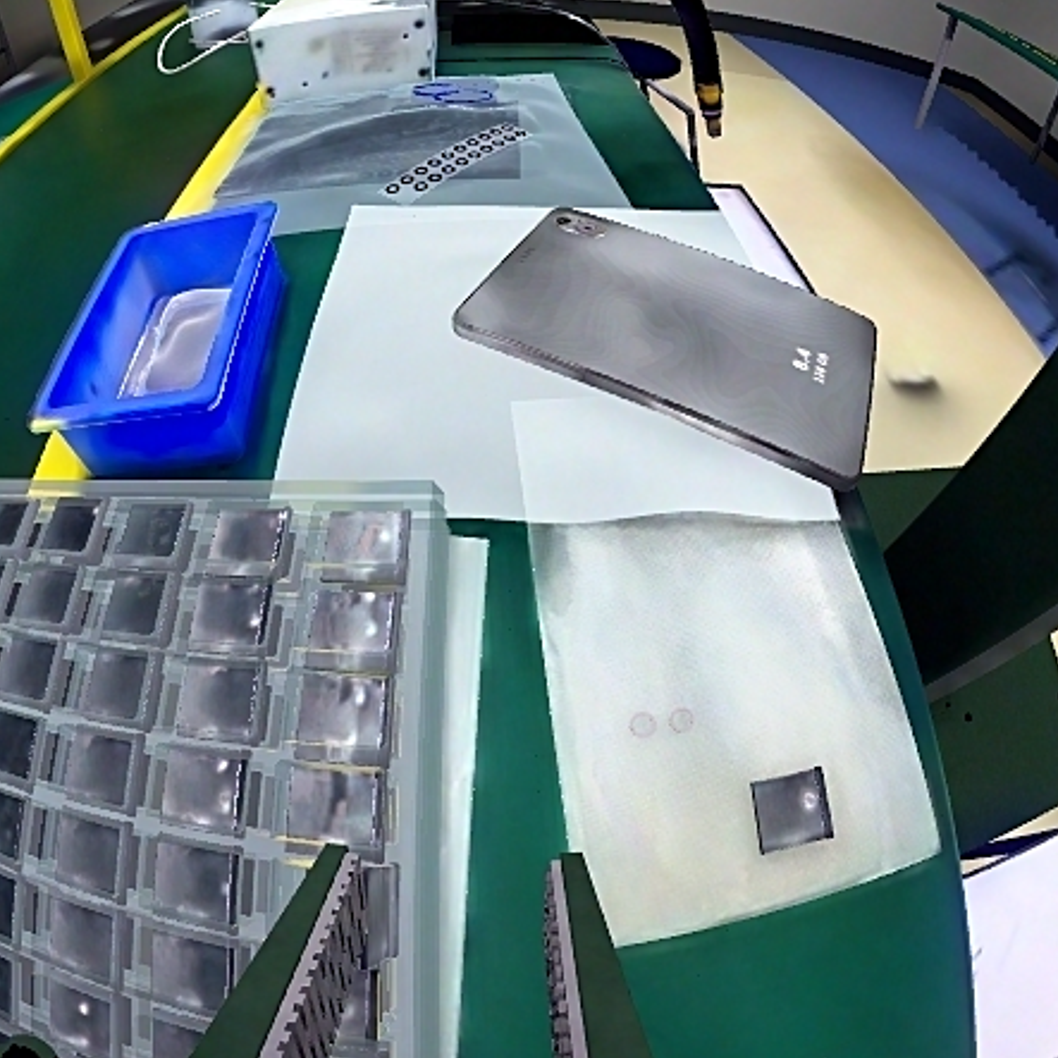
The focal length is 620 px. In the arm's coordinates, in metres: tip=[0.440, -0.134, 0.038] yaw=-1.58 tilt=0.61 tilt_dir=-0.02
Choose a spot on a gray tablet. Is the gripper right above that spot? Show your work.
Gray tablet: pixel (684, 359)
Going straight down, the gripper lands at: (470, 882)
Error right in the picture ≈ 0.094 m
Error up in the picture ≈ 0.212 m
Picture right, in the arm's axes = (cos(yaw), sin(yaw)) = (cos(-1.58), sin(-1.58)) = (-0.009, -1.000)
Picture up, in the arm's axes = (-sin(yaw), cos(yaw)) = (1.000, -0.009)
Move = error right × picture right + error up × picture up = 0.094 × (-0.009, -1.000) + 0.212 × (1.000, -0.009) = (0.211, -0.096) m
New position = tip + move = (0.440, -0.134) + (0.211, -0.096) = (0.651, -0.230) m
Length of the move = √(0.211² + (-0.096)²) = 0.232 m
Lined up (within 0.02 m)? 0.232 ≥ 0.02, so no
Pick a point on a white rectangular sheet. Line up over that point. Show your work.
White rectangular sheet: pixel (376, 407)
Going straight down, the gripper lands at: (470, 882)
Error right in the picture ≈ -0.046 m
Error up in the picture ≈ 0.190 m
Picture right, in the arm's axes = (cos(yaw), sin(yaw)) = (cos(-1.58), sin(-1.58)) = (-0.009, -1.000)
Picture up, in the arm's axes = (-sin(yaw), cos(yaw)) = (1.000, -0.009)
Move = error right × picture right + error up × picture up = -0.046 × (-0.009, -1.000) + 0.190 × (1.000, -0.009) = (0.190, 0.044) m
New position = tip + move = (0.440, -0.134) + (0.190, 0.044) = (0.630, -0.090) m
Length of the move = √(0.190² + 0.044²) = 0.195 m
Lined up before the move (within 0.02 m)? 0.195 ≥ 0.02, so no
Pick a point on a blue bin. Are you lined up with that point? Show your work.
Blue bin: pixel (94, 392)
Going straight down, the gripper lands at: (470, 882)
Error right in the picture ≈ -0.194 m
Error up in the picture ≈ 0.193 m
Picture right, in the arm's axes = (cos(yaw), sin(yaw)) = (cos(-1.58), sin(-1.58)) = (-0.009, -1.000)
Picture up, in the arm's axes = (-sin(yaw), cos(yaw)) = (1.000, -0.009)
Move = error right × picture right + error up × picture up = -0.194 × (-0.009, -1.000) + 0.193 × (1.000, -0.009) = (0.195, 0.192) m
New position = tip + move = (0.440, -0.134) + (0.195, 0.192) = (0.635, 0.058) m
Length of the move = √(0.195² + 0.192²) = 0.274 m
Lined up (within 0.02 m)? 0.274 ≥ 0.02, so no
